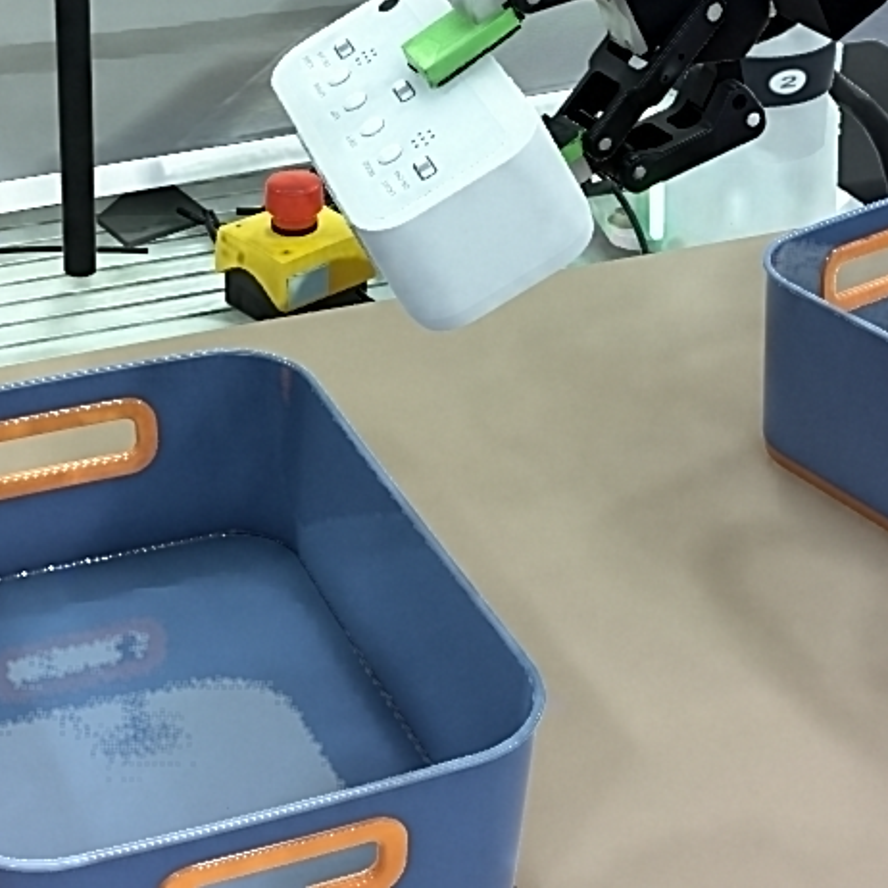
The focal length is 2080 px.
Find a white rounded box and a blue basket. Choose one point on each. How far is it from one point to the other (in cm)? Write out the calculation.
White rounded box: at (458, 222), depth ≈ 64.0 cm
Blue basket: at (256, 739), depth ≈ 77.4 cm
Difference across the image ≈ 20.0 cm
Depth difference = 77.4 - 64.0 = 13.4 cm
Straight-line distance = √(difference across the image² + depth difference²) = √(20.0² + 13.4²) = 24.1 cm
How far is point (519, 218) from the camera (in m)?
0.645
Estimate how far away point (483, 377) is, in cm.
104.3
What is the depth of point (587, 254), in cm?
147.3
